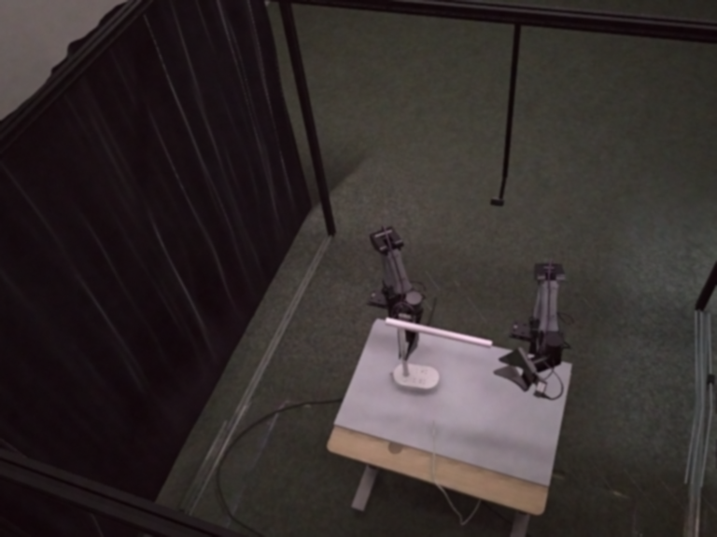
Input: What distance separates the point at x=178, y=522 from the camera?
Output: 3.4 feet
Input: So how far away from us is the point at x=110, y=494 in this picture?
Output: 3.5 feet
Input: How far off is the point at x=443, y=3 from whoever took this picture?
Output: 6.0 feet
